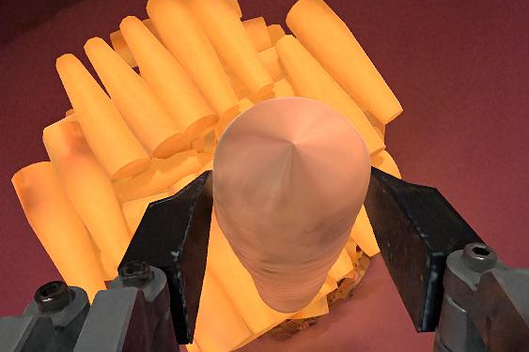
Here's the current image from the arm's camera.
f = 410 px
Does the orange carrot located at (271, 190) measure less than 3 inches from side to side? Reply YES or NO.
YES.
